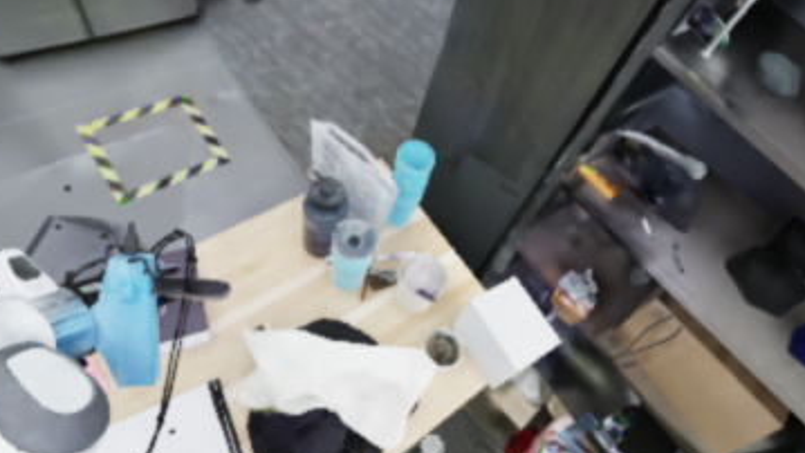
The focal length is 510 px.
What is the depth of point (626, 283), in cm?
157.6
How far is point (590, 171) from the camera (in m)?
1.25
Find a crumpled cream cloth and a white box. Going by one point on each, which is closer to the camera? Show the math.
Crumpled cream cloth: at (301, 357), depth ≈ 86.2 cm
White box: at (489, 324), depth ≈ 98.6 cm
Comparison: 86.2 < 98.6
Closer to the camera: crumpled cream cloth
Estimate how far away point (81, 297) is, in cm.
52.8
